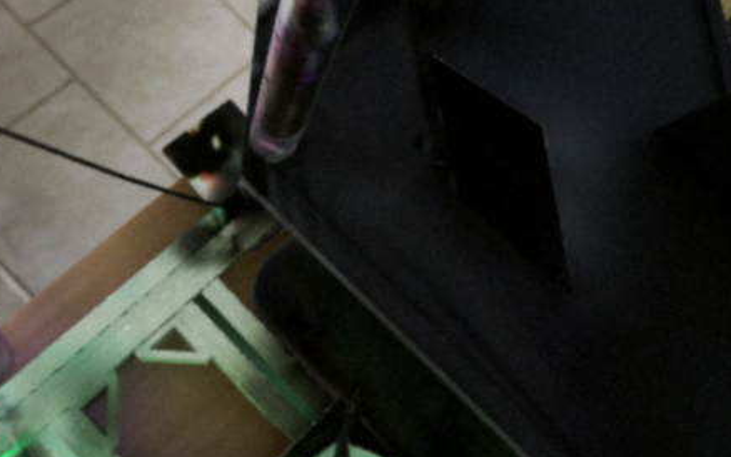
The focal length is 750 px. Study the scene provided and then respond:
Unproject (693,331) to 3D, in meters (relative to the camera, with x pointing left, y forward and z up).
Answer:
(-0.219, 0.500, -0.069)

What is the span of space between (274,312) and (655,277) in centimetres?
25.9

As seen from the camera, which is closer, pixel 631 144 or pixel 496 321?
pixel 496 321

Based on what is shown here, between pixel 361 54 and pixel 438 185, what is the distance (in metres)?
0.103

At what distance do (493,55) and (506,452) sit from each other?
27.7 centimetres

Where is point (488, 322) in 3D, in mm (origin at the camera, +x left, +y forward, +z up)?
(-77, 472, -59)

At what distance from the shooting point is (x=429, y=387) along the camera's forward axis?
524 mm

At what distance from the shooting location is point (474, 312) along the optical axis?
0.472 m

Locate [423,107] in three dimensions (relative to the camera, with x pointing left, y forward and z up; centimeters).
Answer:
(-3.8, 50.1, 8.1)

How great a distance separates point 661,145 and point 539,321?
6.42 inches

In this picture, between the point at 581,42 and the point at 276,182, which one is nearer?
the point at 276,182

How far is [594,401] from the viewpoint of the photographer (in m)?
0.473

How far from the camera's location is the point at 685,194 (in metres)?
0.526

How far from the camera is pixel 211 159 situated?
59.3 centimetres

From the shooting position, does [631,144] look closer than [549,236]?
No

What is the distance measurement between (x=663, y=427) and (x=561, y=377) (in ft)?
0.244

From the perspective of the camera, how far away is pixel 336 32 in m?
0.307

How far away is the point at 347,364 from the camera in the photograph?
517 millimetres

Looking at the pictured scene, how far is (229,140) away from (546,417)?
31.9cm

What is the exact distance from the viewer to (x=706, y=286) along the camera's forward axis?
511 mm

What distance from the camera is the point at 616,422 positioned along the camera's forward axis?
18.61 inches
